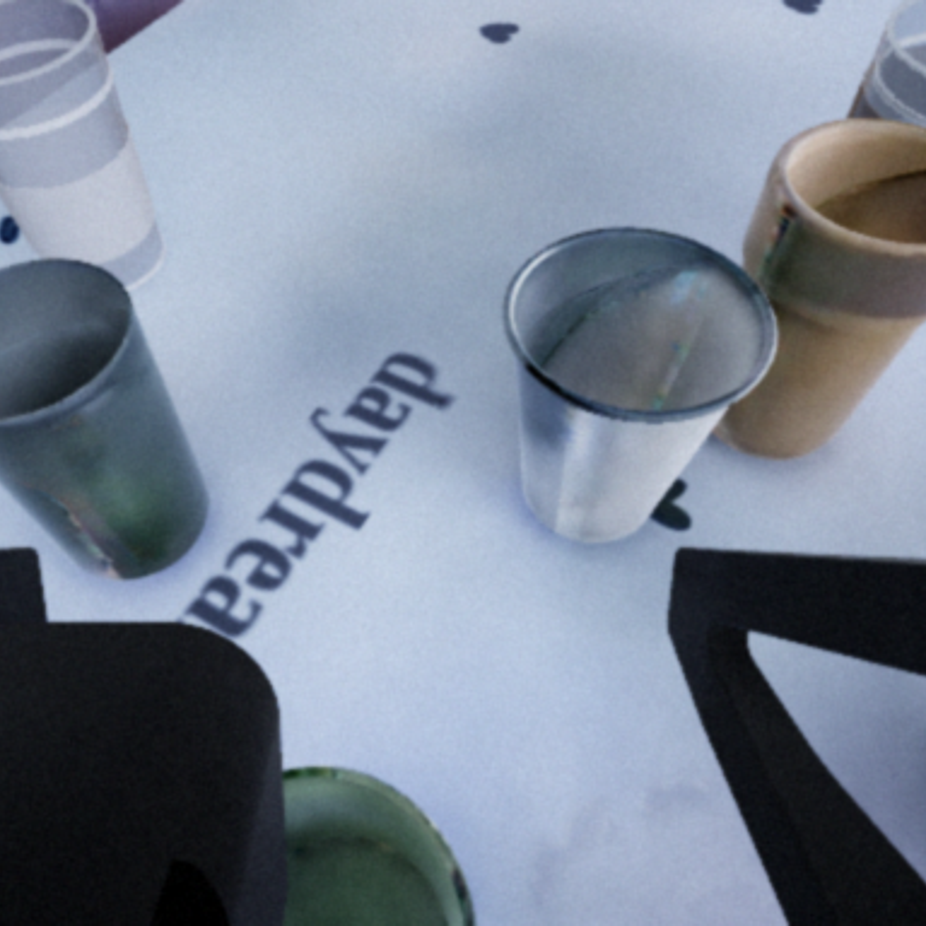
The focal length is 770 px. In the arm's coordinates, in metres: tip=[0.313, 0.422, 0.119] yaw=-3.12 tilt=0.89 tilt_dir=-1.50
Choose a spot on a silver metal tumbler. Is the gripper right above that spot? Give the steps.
Silver metal tumbler: pixel (652, 307)
Going straight down, the gripper lands at: (402, 801)
Offset right in the picture ~ 0.096 m
Offset up in the picture ~ 0.151 m
Picture right, in the arm's axes = (cos(yaw), sin(yaw)) = (cos(-3.12), sin(-3.12)) = (-1.000, -0.022)
Picture up, in the arm's axes = (-sin(yaw), cos(yaw)) = (0.022, -1.000)
Move = offset right * picture right + offset up * picture up = 0.096 * (-1.000, -0.022) + 0.151 * (0.022, -1.000) = (-0.093, -0.153) m
Goal = tip + move = (0.313, 0.422) + (-0.093, -0.153) = (0.220, 0.269) m
Length of the move = sqrt((-0.093)**2 + (-0.153)**2) = 0.179 m
Lined up (within 0.02 m)? 0.179 >= 0.02, so no
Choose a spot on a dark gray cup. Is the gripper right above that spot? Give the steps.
Dark gray cup: pixel (6, 367)
Going straight down, the gripper lands at: (402, 801)
Offset right in the picture ~ -0.138 m
Offset up in the picture ~ 0.133 m
Picture right, in the arm's axes = (cos(yaw), sin(yaw)) = (cos(-3.12), sin(-3.12)) = (-1.000, -0.022)
Picture up, in the arm's axes = (-sin(yaw), cos(yaw)) = (0.022, -1.000)
Move = offset right * picture right + offset up * picture up = -0.138 * (-1.000, -0.022) + 0.133 * (0.022, -1.000) = (0.141, -0.130) m
Goal = tip + move = (0.313, 0.422) + (0.141, -0.130) = (0.454, 0.292) m
Length of the move = sqrt(0.141**2 + (-0.130)**2) = 0.192 m
Lined up (within 0.02 m)? 0.192 >= 0.02, so no
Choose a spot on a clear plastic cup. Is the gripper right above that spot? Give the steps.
Clear plastic cup: pixel (80, 162)
Going straight down, the gripper lands at: (402, 801)
Offset right in the picture ~ -0.137 m
Offset up in the picture ~ 0.253 m
Picture right, in the arm's axes = (cos(yaw), sin(yaw)) = (cos(-3.12), sin(-3.12)) = (-1.000, -0.022)
Picture up, in the arm's axes = (-sin(yaw), cos(yaw)) = (0.022, -1.000)
Move = offset right * picture right + offset up * picture up = -0.137 * (-1.000, -0.022) + 0.253 * (0.022, -1.000) = (0.143, -0.250) m
Goal = tip + move = (0.313, 0.422) + (0.143, -0.250) = (0.456, 0.172) m
Length of the move = sqrt(0.143**2 + (-0.250)**2) = 0.288 m
Lined up (within 0.02 m)? 0.288 >= 0.02, so no
